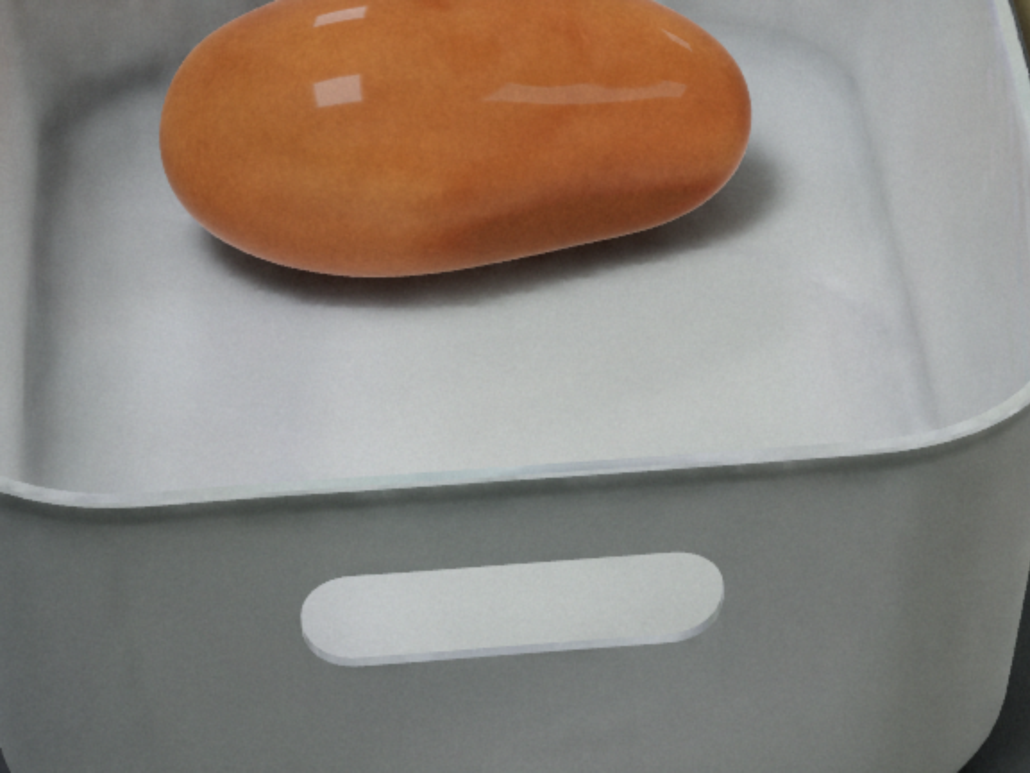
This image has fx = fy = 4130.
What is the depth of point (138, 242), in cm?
87.4
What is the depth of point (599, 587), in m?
0.784
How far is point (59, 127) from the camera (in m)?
0.907
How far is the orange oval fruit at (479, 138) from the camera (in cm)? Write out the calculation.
Real size ≈ 12.1 cm
Edge pixels: (159, 138), (749, 138)
Size in pixels = 749 − 159 = 590 px
Depth = focal length × real size ÷ size in pixels = 4130 × 12.1 ÷ 590 = 84.7 cm
